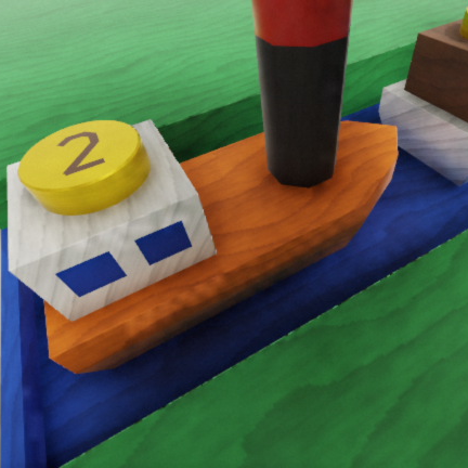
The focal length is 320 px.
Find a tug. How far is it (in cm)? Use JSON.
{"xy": [248, 202], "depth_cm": 7.3}
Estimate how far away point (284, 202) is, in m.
0.072
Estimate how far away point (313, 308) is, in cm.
7.4
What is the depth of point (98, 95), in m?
0.108
